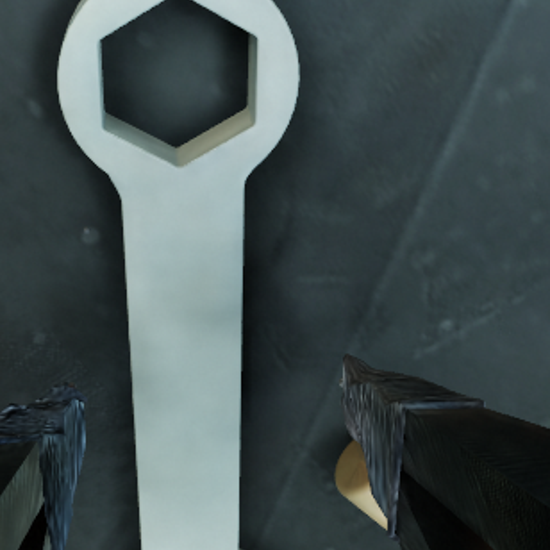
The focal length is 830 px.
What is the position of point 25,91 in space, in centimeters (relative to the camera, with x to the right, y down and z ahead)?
(-4.1, -3.0, 13.2)

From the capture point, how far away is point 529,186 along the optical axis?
0.16 m

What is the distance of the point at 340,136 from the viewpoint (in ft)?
0.47

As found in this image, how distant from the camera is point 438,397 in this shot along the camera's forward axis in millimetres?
126

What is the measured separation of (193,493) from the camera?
0.17 meters

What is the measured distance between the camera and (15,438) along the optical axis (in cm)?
11.4

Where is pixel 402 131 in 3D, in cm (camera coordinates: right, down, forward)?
(2.2, -2.5, 14.6)

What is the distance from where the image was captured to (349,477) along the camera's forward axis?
0.17 m

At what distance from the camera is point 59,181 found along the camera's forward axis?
0.14 metres

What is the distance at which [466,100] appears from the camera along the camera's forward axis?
14.6 centimetres

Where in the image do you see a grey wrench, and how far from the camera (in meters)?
(175, 445), 0.159 meters
